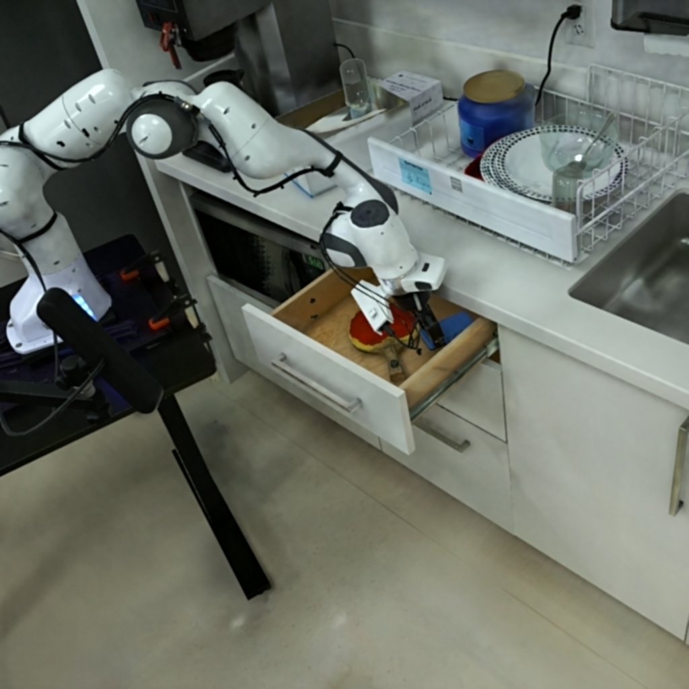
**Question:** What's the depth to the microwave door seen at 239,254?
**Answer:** 226 centimetres from the camera.

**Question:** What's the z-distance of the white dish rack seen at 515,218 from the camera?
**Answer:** Approximately 159 centimetres.

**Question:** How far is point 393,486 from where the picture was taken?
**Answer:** Looks like 237 centimetres.

